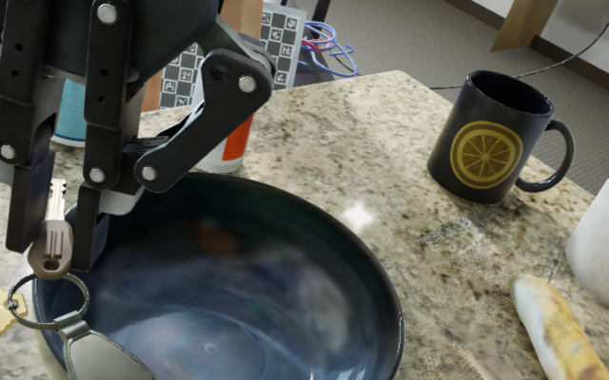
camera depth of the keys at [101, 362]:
21.1 centimetres
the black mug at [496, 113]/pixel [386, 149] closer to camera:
the black mug at [496, 113]
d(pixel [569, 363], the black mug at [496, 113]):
22.4 centimetres
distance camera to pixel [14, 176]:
22.4 centimetres
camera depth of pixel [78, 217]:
22.9 centimetres
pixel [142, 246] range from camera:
38.5 centimetres
